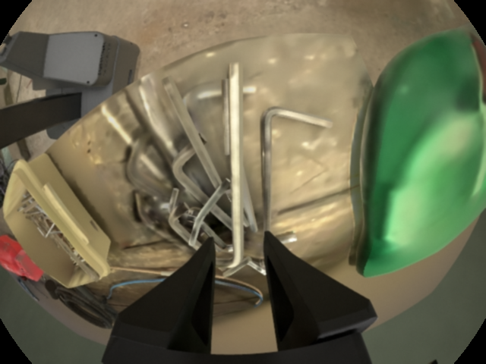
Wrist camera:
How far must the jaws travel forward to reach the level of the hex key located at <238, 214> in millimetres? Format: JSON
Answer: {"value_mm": 33}
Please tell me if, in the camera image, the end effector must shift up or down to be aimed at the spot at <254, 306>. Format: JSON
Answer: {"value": "down"}
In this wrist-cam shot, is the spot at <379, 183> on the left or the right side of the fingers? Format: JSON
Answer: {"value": "right"}
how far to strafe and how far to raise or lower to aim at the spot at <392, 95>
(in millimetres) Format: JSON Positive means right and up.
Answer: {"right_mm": 112, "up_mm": 95}
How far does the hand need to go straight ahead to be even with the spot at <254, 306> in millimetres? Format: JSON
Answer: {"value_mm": 55}
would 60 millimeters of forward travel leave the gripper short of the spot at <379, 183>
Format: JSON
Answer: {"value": false}
